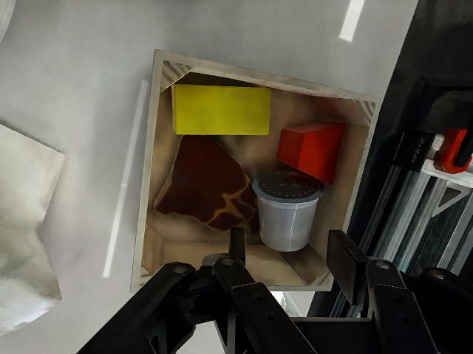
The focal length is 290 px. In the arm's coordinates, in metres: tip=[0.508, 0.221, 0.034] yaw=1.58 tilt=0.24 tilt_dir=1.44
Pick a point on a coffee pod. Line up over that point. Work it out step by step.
Coffee pod: pixel (285, 195)
Spot straight below the gripper: (252, 204)
Offset right in the image ≈ 0.012 m
Offset up in the image ≈ 0.017 m
Image right, in the arm's axes = (cos(yaw), sin(yaw)) = (cos(1.58), sin(1.58)) = (-0.009, 1.000)
Image up, in the arm's axes = (-sin(yaw), cos(yaw)) = (-1.000, -0.009)
Move = offset right * image right + offset up * image up = 0.012 * (-0.009, 1.000) + 0.017 * (-1.000, -0.009) = (-0.017, 0.012) m
New position = tip + move = (0.508, 0.221) + (-0.017, 0.012) = (0.491, 0.233) m
Distance to move = sqrt((-0.017)^2 + 0.012^2) = 0.021 m
Lined up before moving (within 0.02 m)? 0.021 >= 0.02, so no
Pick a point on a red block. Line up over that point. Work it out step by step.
Red block: pixel (321, 139)
Spot straight below the gripper: (252, 204)
Offset right in the image ≈ 0.037 m
Offset up in the image ≈ 0.054 m
Image right, in the arm's axes = (cos(yaw), sin(yaw)) = (cos(1.58), sin(1.58)) = (-0.009, 1.000)
Image up, in the arm's axes = (-sin(yaw), cos(yaw)) = (-1.000, -0.009)
Move = offset right * image right + offset up * image up = 0.037 * (-0.009, 1.000) + 0.054 * (-1.000, -0.009) = (-0.054, 0.037) m
New position = tip + move = (0.508, 0.221) + (-0.054, 0.037) = (0.454, 0.258) m
Distance to move = sqrt((-0.054)^2 + 0.037^2) = 0.065 m
Lined up before moving (within 0.02 m)? 0.065 >= 0.02, so no
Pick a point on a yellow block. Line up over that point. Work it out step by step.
Yellow block: pixel (191, 104)
Spot straight below the gripper: (252, 204)
Offset right in the image ≈ -0.047 m
Offset up in the image ≈ 0.074 m
Image right, in the arm's axes = (cos(yaw), sin(yaw)) = (cos(1.58), sin(1.58)) = (-0.009, 1.000)
Image up, in the arm's axes = (-sin(yaw), cos(yaw)) = (-1.000, -0.009)
Move = offset right * image right + offset up * image up = -0.047 * (-0.009, 1.000) + 0.074 * (-1.000, -0.009) = (-0.074, -0.048) m
New position = tip + move = (0.508, 0.221) + (-0.074, -0.048) = (0.434, 0.173) m
Distance to move = sqrt((-0.074)^2 + (-0.048)^2) = 0.088 m
Lined up before moving (within 0.02 m)? 0.088 >= 0.02, so no
